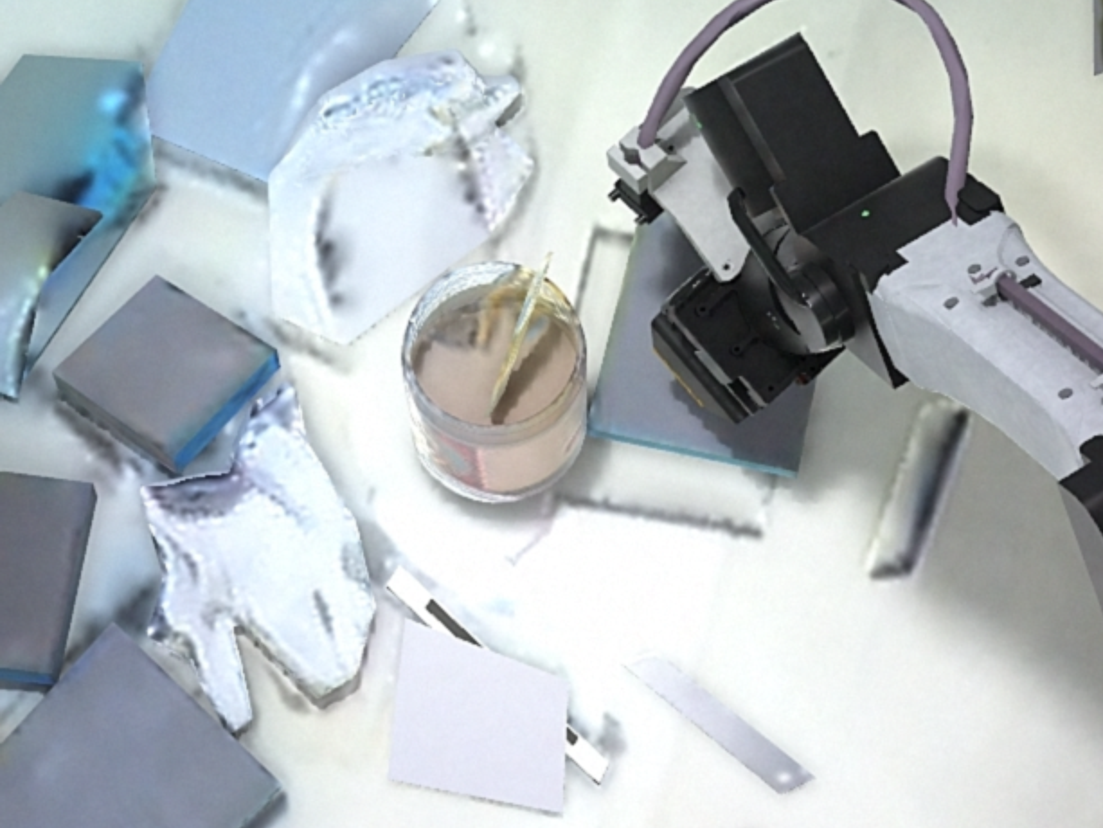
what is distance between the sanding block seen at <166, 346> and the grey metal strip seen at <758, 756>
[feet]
1.1 feet
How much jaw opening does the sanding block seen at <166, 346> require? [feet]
0.2 feet
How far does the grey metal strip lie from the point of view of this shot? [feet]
5.9 feet
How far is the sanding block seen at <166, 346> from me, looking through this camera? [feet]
6.0 feet
